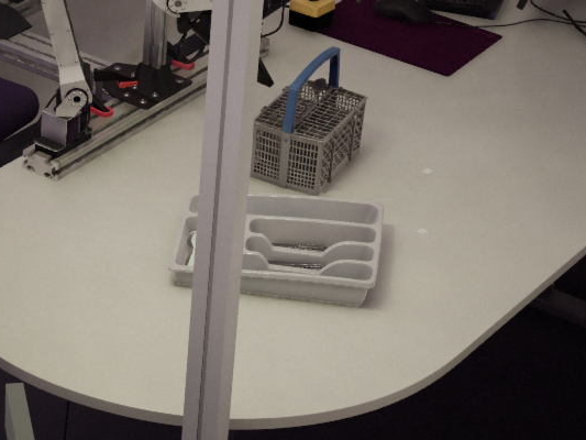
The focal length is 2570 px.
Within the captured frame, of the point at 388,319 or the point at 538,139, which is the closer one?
the point at 388,319

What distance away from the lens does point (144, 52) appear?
4993 mm

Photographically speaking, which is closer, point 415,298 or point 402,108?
point 415,298

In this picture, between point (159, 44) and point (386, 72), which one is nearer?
point (159, 44)

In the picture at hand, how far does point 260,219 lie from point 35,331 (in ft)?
1.682

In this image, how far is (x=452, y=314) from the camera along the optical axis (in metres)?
4.488

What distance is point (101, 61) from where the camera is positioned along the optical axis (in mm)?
5135

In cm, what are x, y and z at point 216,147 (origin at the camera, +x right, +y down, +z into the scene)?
(-11.5, -10.8, 384.5)

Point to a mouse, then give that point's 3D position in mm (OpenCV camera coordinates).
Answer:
[404,10], at (237, -447, 5489)

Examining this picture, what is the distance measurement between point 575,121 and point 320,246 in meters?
0.802

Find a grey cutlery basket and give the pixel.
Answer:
(294, 140)

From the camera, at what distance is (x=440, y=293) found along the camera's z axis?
4546 mm

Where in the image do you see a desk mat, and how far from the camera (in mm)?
(422, 46), 5402 mm

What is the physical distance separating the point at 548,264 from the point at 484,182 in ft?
1.014

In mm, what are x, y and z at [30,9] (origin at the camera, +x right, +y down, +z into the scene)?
(-548, -439, 5370)

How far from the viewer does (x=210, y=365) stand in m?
4.024

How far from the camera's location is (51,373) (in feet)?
13.842

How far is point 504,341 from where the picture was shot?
19.111 feet

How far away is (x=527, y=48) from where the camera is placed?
5.443 meters

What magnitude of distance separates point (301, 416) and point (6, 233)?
0.733 m
